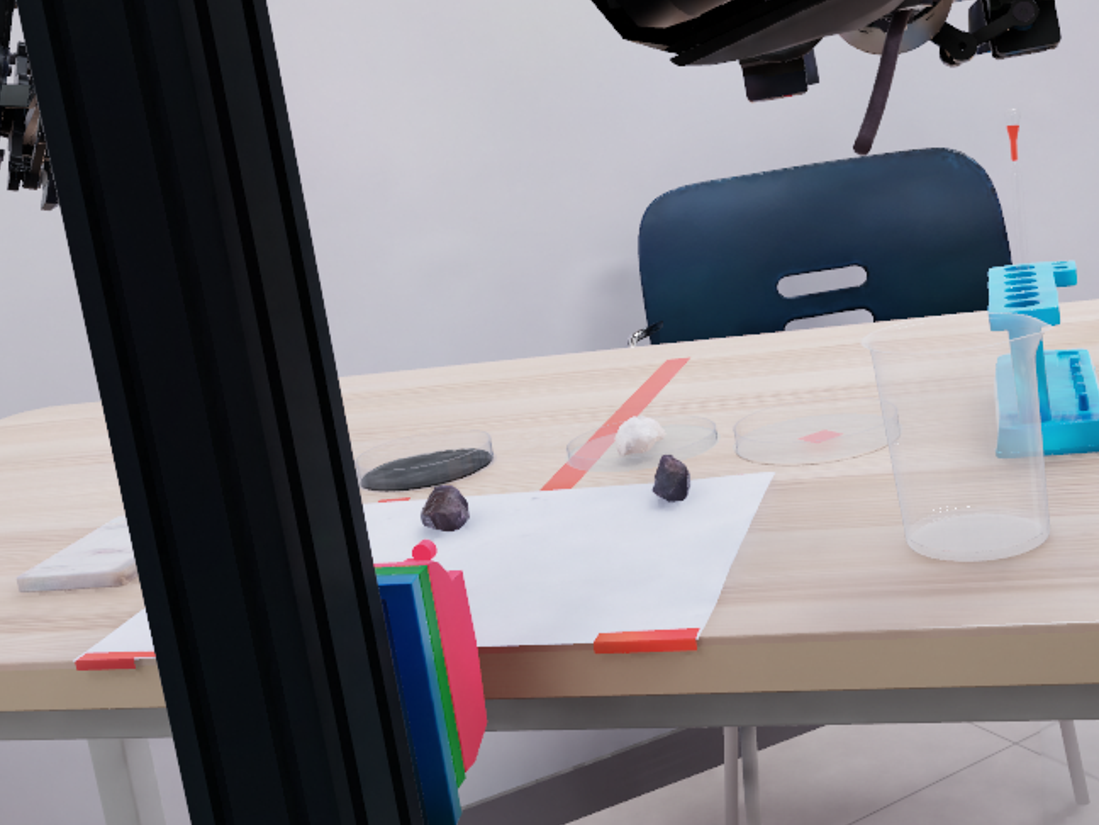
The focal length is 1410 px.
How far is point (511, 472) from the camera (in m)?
0.85
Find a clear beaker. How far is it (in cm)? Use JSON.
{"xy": [964, 445], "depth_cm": 58.7}
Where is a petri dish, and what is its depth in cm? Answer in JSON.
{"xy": [451, 452], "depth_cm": 91.7}
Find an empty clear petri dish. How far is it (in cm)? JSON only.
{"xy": [791, 445], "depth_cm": 77.4}
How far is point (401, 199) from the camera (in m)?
1.76
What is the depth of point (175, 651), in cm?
49.0
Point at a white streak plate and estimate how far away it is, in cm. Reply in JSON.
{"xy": [111, 550], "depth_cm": 79.3}
